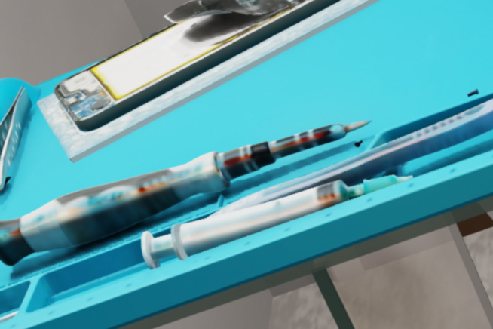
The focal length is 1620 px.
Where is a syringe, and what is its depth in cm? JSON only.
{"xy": [289, 207], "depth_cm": 57.9}
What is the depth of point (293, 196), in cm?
58.1
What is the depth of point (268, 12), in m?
0.778
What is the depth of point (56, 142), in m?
0.784
